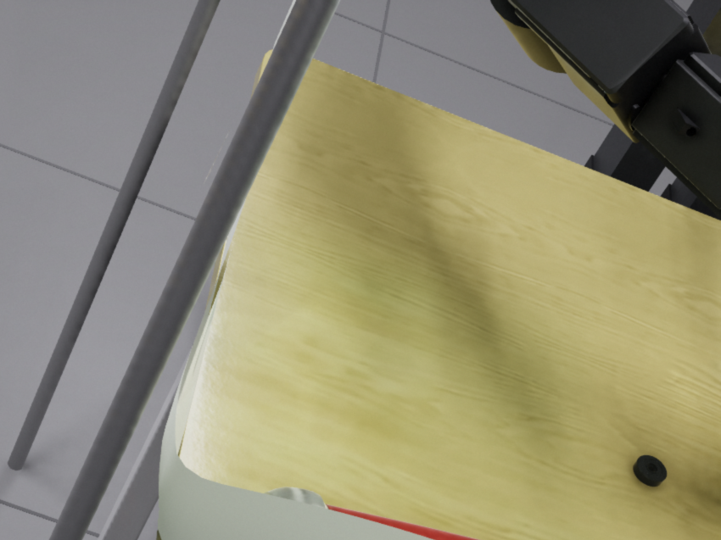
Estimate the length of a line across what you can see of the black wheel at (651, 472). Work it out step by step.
True size ≈ 2.8 cm
Opposite edges: (637, 458), (662, 483)
Apparent size = sqrt((662 - 637)^2 + (483 - 458)^2) = 35 px
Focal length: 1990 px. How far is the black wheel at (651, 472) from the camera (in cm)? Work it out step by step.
Depth = focal length * true size / apparent size = 1990 * 2.8 / 35 = 159.2 cm
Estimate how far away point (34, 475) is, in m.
2.379
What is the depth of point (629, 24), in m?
1.478
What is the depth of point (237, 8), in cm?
312.4
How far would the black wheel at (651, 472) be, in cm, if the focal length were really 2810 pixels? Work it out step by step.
Depth = focal length * true size / apparent size = 2810 * 2.8 / 35 = 224.8 cm
